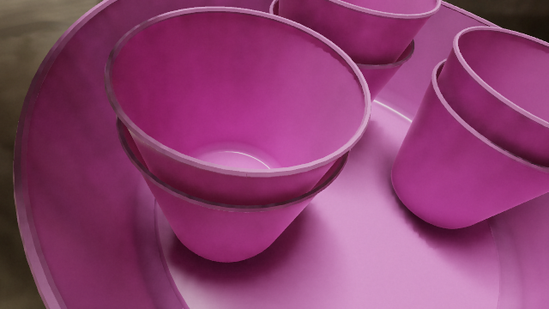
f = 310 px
Range to the surface at x=55, y=185?
A: 4.8 cm
B: 8.8 cm
C: 16.3 cm
D: 2.6 cm
-> B
Where along the depth axis is the pink cup @ x=458, y=173, counting from the camera?
A: 30.0 cm
B: 63.9 cm
C: 14.1 cm
D: 136.3 cm
-> C
Looking at this photo, what's the depth of the surface at x=497, y=131?
A: 12.0 cm
B: 6.4 cm
-> A
is the surface at x=215, y=153 further away than 30 cm from cam
A: Yes
B: No
-> B
In this picture, how far from the camera is the surface at x=72, y=132?
A: 6.4 cm
B: 3.8 cm
C: 10.9 cm
D: 2.2 cm
-> C
